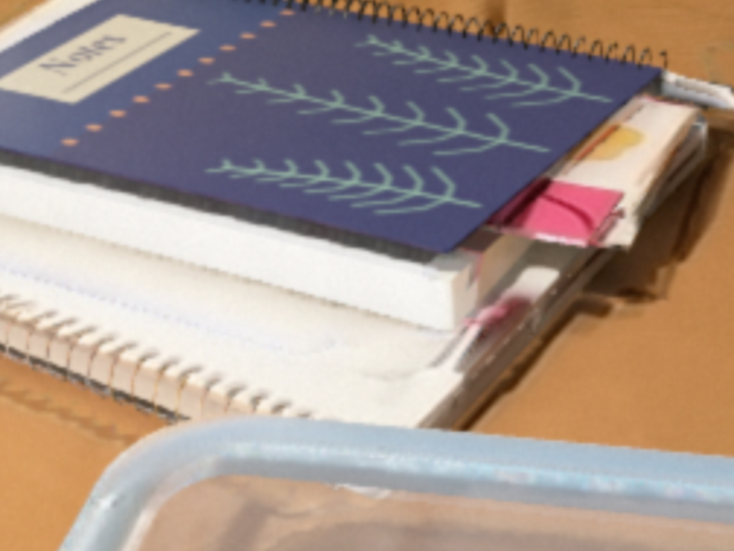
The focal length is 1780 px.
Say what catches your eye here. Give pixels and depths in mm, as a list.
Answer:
- blue spiral notebook [138, 126]: 557 mm

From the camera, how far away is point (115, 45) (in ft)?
2.034

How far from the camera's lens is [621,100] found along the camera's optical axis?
1.839ft

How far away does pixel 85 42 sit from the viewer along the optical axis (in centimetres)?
62.4

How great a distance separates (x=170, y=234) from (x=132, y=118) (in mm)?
51

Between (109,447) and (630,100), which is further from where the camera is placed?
(630,100)

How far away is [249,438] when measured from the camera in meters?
0.388

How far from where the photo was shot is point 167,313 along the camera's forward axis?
0.519 metres

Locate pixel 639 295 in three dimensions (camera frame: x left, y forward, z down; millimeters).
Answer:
(-81, 530, 6)

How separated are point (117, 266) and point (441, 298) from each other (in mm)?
110

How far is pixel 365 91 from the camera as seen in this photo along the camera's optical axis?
574mm

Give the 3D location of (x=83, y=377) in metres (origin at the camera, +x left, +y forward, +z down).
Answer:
(0.082, 0.518, 0.029)

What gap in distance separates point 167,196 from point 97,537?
18.9 cm

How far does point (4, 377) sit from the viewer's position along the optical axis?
522 mm

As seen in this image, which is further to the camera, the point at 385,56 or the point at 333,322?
the point at 385,56

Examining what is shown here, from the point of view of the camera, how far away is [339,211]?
0.498 meters

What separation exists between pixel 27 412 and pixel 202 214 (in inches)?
3.00

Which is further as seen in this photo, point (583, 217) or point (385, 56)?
point (385, 56)
